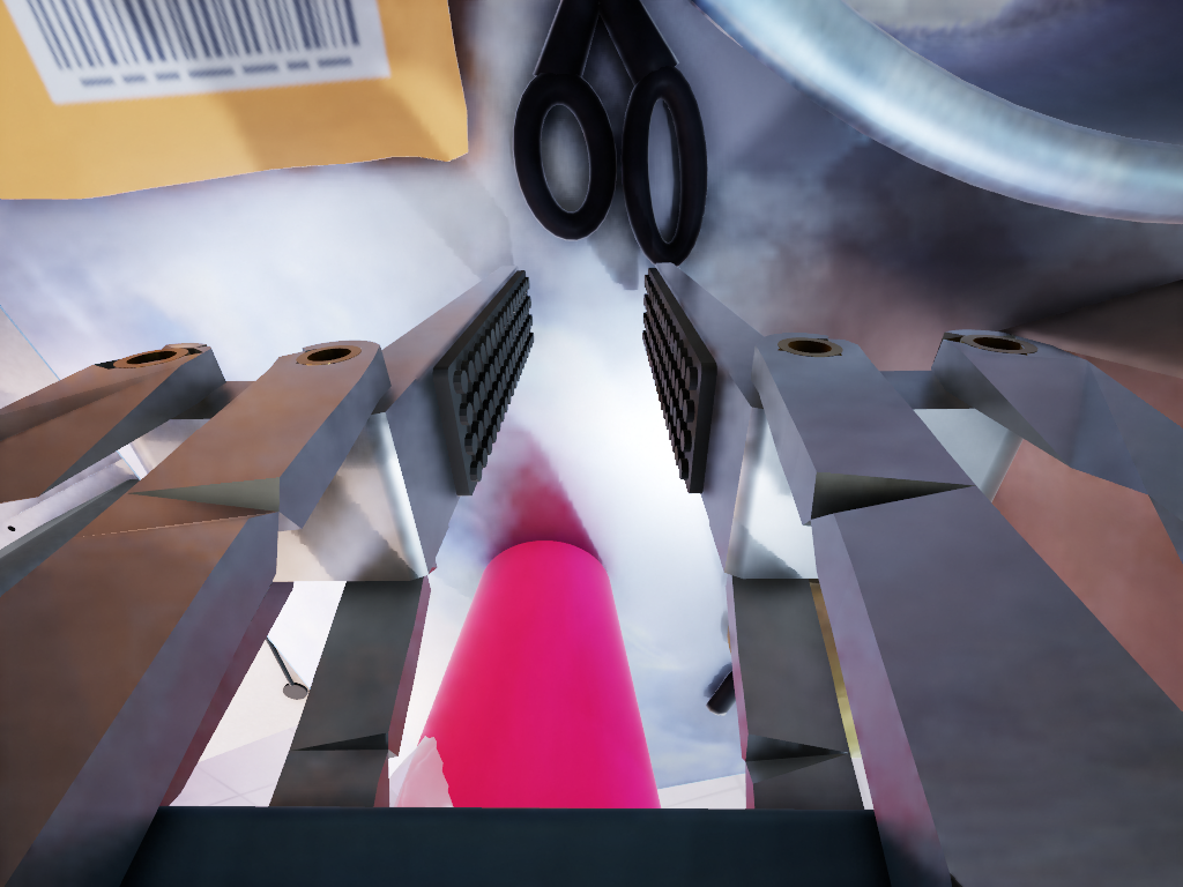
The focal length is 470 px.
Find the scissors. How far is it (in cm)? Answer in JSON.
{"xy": [661, 77], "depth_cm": 11.4}
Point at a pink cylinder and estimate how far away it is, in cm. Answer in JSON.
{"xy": [550, 650], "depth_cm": 13.5}
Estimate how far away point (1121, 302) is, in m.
0.15
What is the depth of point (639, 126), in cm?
11.9
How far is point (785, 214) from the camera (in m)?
0.14
